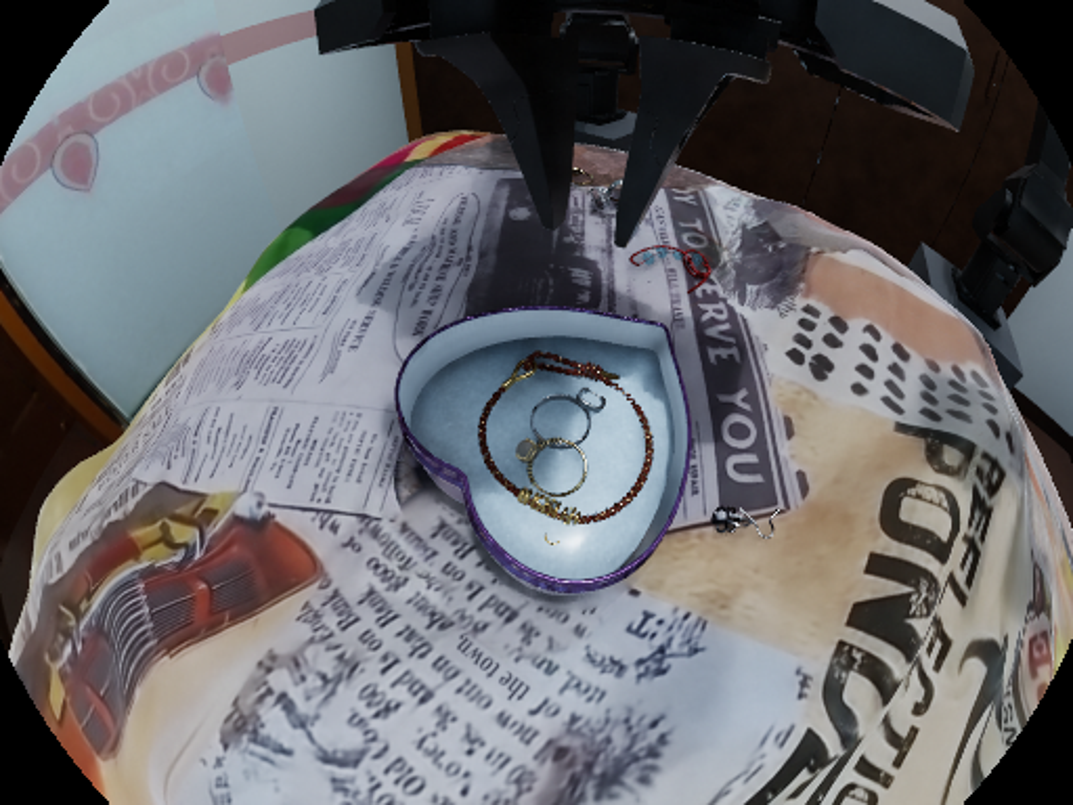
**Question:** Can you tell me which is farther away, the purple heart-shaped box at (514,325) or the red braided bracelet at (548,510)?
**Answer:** Of the purple heart-shaped box at (514,325) and the red braided bracelet at (548,510), the more remote from the camera is the purple heart-shaped box.

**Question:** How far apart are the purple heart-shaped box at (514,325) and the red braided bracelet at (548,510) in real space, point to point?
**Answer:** The red braided bracelet at (548,510) lies at a distance from the purple heart-shaped box at (514,325) of about 0.075 m.

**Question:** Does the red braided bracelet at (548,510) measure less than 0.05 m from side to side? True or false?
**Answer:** false

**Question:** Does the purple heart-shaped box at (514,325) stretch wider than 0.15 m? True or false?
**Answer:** false

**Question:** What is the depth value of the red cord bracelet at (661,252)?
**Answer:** The distance from the camera to the red cord bracelet at (661,252) comes out to 0.205 m.

